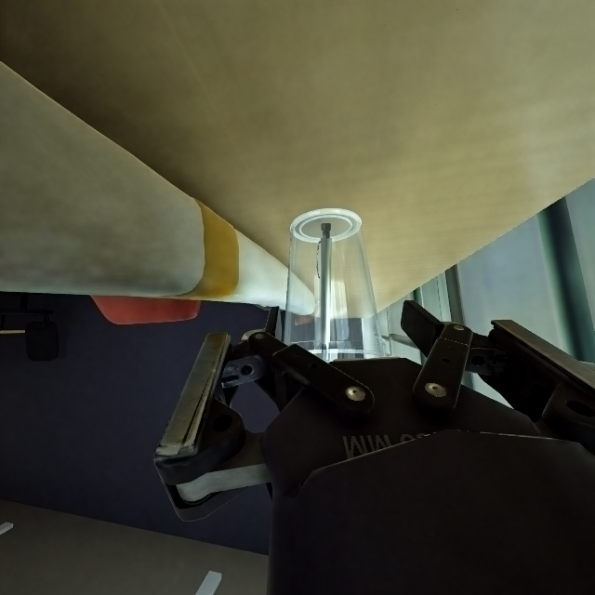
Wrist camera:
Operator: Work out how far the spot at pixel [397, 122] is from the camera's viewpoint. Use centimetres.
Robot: The spot at pixel [397, 122] sits about 10.4 centimetres away.
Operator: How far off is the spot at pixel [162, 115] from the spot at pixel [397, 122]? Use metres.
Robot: ~0.105 metres
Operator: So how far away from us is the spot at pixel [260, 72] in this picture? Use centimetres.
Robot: About 8.2 centimetres from the camera.
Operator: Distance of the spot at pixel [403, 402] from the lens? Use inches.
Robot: Looks like 2.9 inches.
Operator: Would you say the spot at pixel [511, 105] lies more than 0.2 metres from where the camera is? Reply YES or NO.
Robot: NO
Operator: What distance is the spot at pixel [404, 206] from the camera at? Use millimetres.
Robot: About 179 millimetres.
